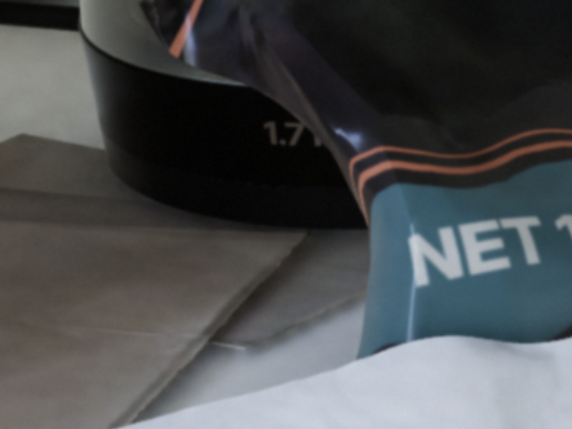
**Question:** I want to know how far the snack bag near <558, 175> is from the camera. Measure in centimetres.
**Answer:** 103.8

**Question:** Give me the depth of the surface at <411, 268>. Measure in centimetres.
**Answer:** 100.9

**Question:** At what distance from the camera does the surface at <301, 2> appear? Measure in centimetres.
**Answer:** 105.5

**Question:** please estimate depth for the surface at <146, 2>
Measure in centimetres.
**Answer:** 107.9

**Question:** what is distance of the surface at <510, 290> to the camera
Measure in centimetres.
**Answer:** 101.0

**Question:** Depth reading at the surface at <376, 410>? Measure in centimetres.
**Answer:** 98.5

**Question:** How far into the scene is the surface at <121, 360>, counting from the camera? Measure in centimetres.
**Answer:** 107.9

